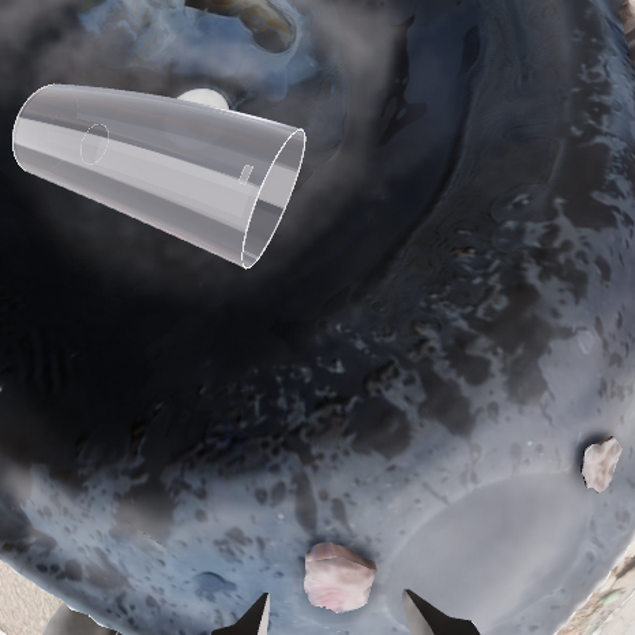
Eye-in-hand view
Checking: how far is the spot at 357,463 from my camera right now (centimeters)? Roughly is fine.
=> 12 cm, roughly.
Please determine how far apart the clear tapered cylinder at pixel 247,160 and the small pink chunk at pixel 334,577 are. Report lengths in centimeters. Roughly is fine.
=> Approximately 19 cm.
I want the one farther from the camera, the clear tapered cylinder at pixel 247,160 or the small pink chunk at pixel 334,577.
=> The clear tapered cylinder, by depth.
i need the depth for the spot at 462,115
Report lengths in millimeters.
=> 183 mm.
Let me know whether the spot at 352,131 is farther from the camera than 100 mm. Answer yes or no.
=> yes
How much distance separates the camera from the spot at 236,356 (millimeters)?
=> Roughly 202 mm.
